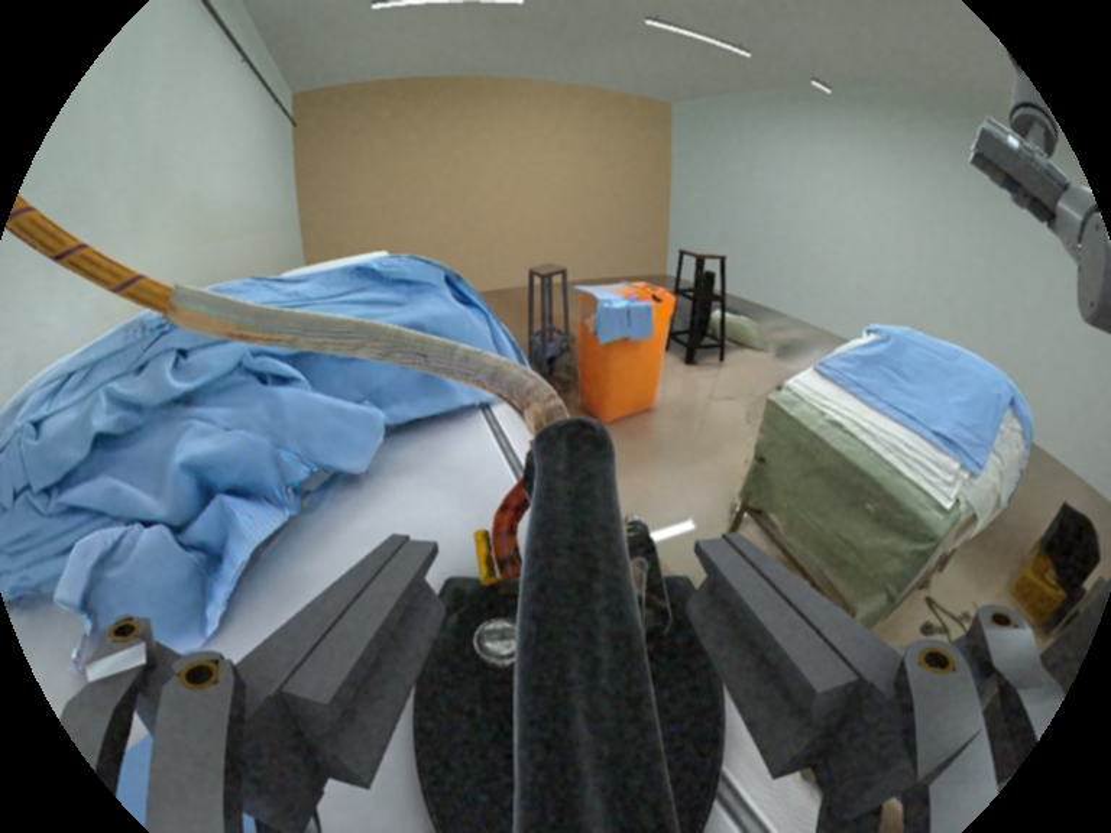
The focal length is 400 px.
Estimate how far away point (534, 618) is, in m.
0.081
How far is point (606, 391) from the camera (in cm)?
190.9
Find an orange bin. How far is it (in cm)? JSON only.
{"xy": [612, 353], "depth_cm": 179.8}
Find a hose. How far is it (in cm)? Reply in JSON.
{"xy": [164, 298], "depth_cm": 11.7}
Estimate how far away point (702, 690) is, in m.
0.133
